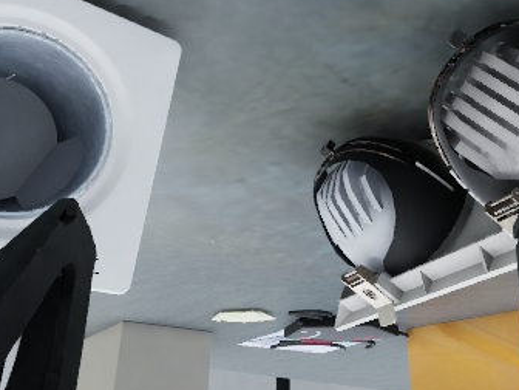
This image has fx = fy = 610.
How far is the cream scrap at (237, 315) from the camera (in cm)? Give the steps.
Real size ≈ 7.8 cm
Edge pixels: (216, 315), (268, 315)
Apparent size = 268 − 216 = 52 px
Distance = focal length × real size ÷ apparent size = 610 × 7.8 ÷ 52 = 91.5 cm
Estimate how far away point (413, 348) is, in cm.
102.6
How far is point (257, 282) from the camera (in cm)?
78.3
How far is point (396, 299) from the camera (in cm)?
37.8
